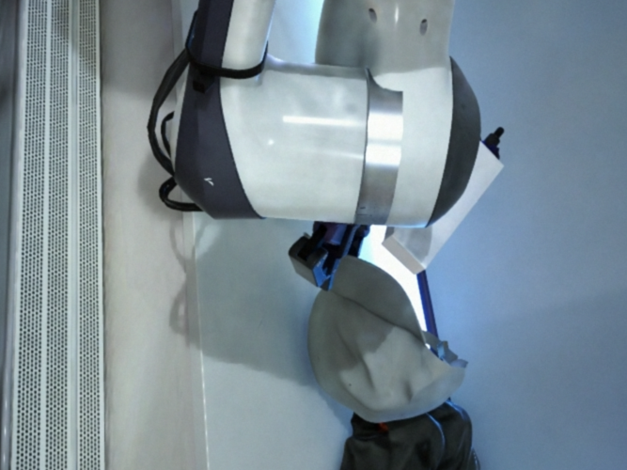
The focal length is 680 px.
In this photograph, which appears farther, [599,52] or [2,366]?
[599,52]

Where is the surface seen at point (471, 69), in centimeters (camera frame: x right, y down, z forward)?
(24.1, -25.3, 104.0)

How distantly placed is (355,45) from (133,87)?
0.538 meters

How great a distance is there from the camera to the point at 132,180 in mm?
848

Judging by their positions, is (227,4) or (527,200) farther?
(527,200)

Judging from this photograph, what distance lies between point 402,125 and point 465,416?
0.607 meters

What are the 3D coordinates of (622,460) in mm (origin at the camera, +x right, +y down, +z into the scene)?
(379, 276, 831)

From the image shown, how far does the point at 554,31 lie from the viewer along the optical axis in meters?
0.971

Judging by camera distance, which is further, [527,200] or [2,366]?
[527,200]

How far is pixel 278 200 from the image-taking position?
1.292 ft

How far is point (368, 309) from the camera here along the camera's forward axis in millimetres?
717

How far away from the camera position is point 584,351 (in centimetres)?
87.7

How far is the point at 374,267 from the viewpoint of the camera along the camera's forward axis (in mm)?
670

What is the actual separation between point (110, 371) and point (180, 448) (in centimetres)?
15.2

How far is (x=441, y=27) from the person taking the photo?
40.3 cm

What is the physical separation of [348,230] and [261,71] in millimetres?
254

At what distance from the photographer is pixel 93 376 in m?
0.779

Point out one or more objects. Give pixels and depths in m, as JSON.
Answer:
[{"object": "grey cap", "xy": [376, 341], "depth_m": 0.716}]
